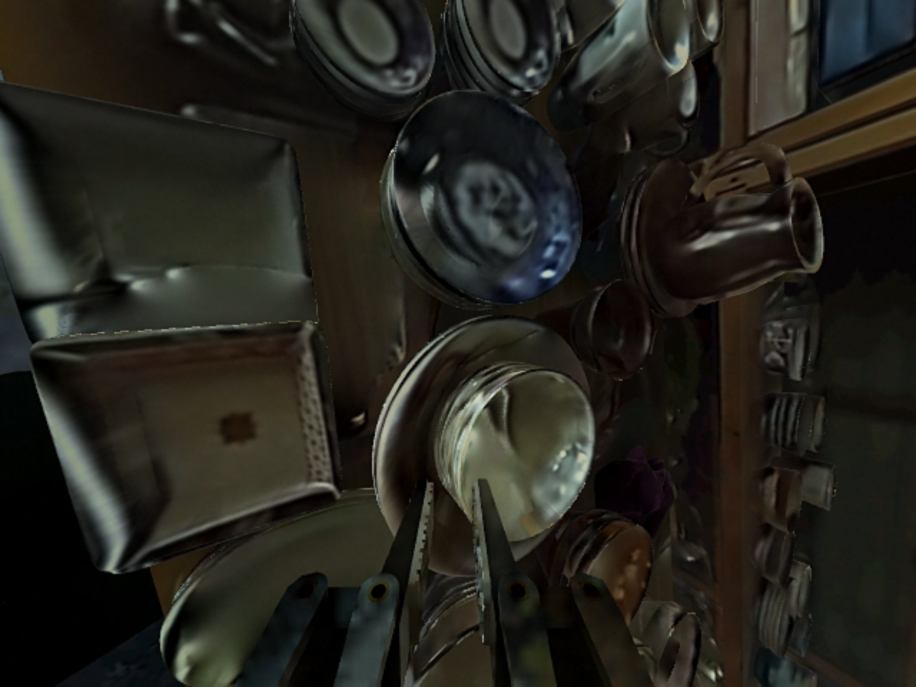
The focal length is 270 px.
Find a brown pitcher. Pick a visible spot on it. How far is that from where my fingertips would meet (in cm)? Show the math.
Where the fingertips would meet: pixel (452, 505), depth: about 13.5 cm
Brown pitcher: pixel (726, 259), depth: about 24.9 cm
Forward = object depth - fingertip depth = 24.9 - 13.5 = 11.4 cm
Right of the fingertips: about 24.7 cm
Down from the fingertips: about -15.6 cm
Straight-line distance = sqrt(forward^2 + right^2 + down^2) = sqrt(11.4^2 + 24.7^2 + (-15.6)^2) = 31.4 cm
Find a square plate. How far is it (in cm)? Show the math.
Location: (223, 454)
Edges: (172, 329), (224, 538)
Apparent size = sqrt((224 - 172)^2 + (538 - 329)^2) = 215 px
True size: about 11.4 cm
Depth = focal length * true size / apparent size = 270 * 11.4 / 215 = 14.3 cm
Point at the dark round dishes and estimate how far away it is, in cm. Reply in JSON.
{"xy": [468, 183], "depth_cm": 19.0}
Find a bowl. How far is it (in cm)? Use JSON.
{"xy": [507, 424], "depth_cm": 20.0}
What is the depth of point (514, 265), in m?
0.197
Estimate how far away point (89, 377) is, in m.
0.121
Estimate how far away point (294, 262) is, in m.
0.170
